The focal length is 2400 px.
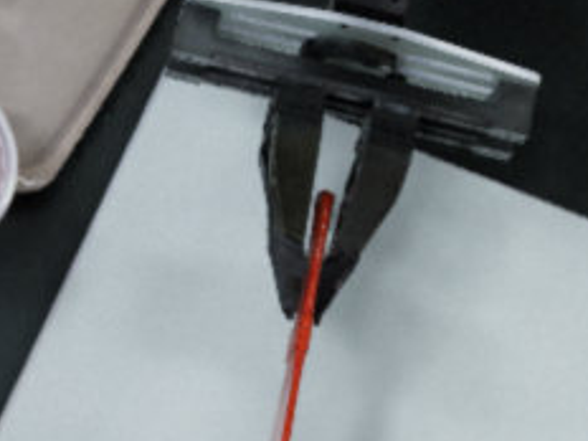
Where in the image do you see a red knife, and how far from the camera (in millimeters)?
(320,224), 966 millimeters

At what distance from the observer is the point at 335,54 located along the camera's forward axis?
3.188ft

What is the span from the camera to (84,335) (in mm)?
1053

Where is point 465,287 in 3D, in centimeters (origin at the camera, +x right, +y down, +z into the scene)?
(7.9, 3.1, 110.3)

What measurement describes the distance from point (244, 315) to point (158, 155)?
0.294 ft

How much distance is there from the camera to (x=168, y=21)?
3.791ft

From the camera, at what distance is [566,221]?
1133mm

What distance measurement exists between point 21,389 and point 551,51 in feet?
1.084

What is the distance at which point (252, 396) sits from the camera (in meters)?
1.054

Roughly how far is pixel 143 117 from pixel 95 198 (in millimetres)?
48

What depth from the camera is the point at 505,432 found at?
1.069 meters

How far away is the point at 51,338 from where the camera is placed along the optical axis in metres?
1.049

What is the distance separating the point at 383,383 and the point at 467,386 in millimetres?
39

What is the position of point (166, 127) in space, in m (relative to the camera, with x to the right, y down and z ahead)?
(-0.060, -0.043, 1.116)

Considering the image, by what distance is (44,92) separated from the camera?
1.119m
